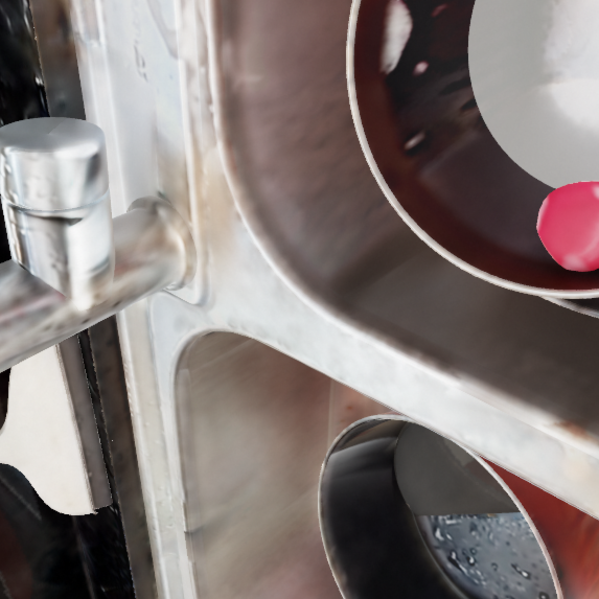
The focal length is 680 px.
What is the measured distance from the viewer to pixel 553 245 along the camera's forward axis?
0.772 feet

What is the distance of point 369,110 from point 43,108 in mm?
156

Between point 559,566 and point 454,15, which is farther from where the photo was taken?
point 559,566

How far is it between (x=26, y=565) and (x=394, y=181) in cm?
42.4

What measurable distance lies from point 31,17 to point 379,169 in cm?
16.5

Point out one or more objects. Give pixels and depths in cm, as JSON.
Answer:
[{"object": "white squeegee", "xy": [42, 451], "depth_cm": 41.1}, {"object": "chrome tap", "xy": [35, 305], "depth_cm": 26.5}, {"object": "tap lever handle", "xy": [61, 155], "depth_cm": 24.4}]

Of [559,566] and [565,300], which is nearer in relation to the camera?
[565,300]

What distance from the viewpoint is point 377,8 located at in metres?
0.246

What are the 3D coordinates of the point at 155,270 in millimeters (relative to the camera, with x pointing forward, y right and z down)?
(307, -65, -13)

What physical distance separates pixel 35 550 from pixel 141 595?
0.088 m

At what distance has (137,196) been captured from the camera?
0.333 metres

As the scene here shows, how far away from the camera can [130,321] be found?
0.383 meters

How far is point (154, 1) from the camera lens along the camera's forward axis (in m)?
0.270

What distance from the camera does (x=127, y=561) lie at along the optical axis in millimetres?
487

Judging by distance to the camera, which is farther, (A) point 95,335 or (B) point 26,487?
(B) point 26,487

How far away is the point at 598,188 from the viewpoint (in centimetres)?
21.5

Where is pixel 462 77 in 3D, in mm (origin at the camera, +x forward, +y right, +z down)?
(286, 67, -92)

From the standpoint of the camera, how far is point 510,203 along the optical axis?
27.6cm
